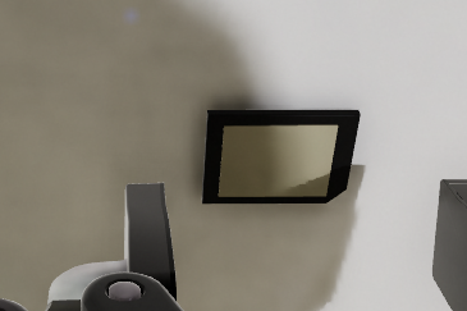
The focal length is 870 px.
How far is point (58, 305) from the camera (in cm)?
12.7
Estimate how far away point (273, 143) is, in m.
0.184
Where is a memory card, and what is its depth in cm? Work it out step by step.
Location: (266, 174)
Edge pixels: (205, 156), (353, 156)
Apparent size = 353 − 205 = 148 px
Real size ≈ 3.2 cm
Depth = focal length × real size ÷ apparent size = 870 × 3.2 ÷ 148 = 18.8 cm
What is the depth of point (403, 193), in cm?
19.7
